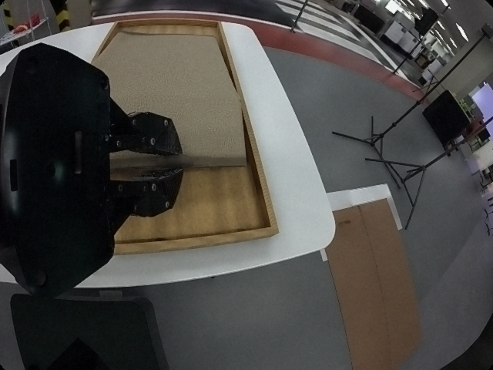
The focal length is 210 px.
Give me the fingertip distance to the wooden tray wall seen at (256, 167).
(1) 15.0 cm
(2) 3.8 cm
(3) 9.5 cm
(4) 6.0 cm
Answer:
3
